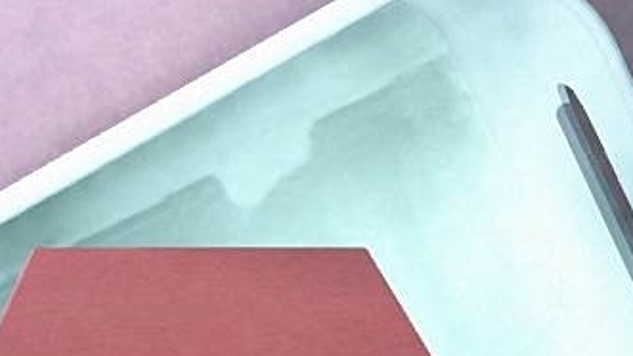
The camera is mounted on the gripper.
I'm trying to figure out how much farther back the spot at pixel (320, 222) is than the spot at pixel (73, 178). Any idea? [m] Round it.

0.13

What's the camera's distance to the spot at pixel (43, 345)? [m] Round it.

0.14

I'd like the distance from the camera to the spot at pixel (362, 335). [m] Round it.

0.15

Which one is closer up, the spot at pixel (387, 207) or the spot at pixel (130, 320)?

spot at pixel (130, 320)

What's the camera depth reading for the spot at pixel (414, 211)? [m] Round it.

0.33

Kindly provide the distance between the spot at pixel (73, 178) and the spot at pixel (387, 207). [m] Round it.

0.15

